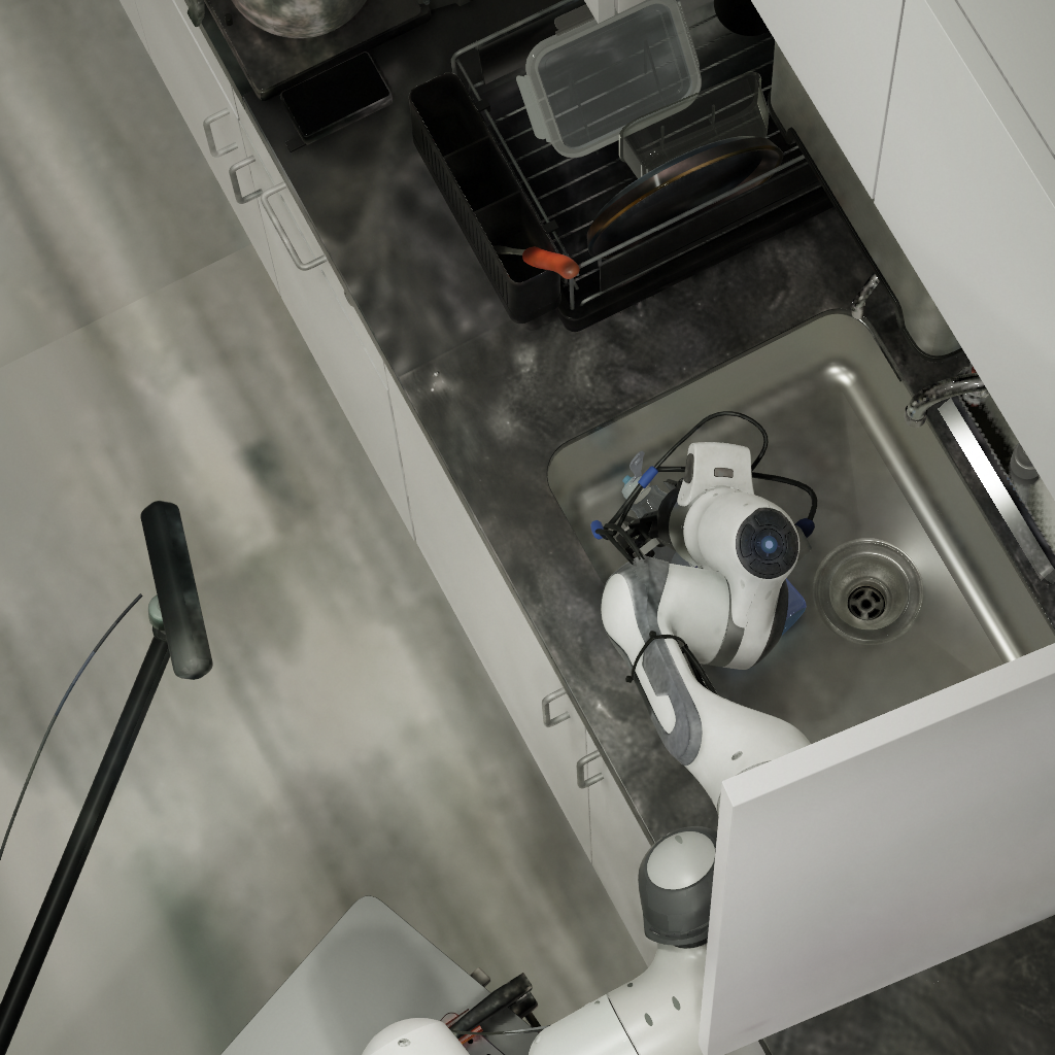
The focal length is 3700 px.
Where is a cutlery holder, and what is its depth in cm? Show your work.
Location: (445, 121)
Endpoints: (428, 81), (554, 309)
Size in pixels = sqrt((554 - 428)^2 + (309 - 81)^2) = 260 px
Real size: about 27.8 cm
Depth = focal length * real size / size in pixels = 3700 * 27.8 / 260 = 395.6 cm
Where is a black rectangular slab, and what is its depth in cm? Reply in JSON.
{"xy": [377, 104], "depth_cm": 406.9}
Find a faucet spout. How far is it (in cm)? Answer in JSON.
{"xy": [932, 395], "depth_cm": 367.2}
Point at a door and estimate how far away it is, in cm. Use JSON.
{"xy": [872, 906], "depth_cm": 291.1}
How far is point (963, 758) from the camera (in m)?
2.542
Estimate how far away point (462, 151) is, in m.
3.904
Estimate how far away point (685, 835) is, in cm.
346.0
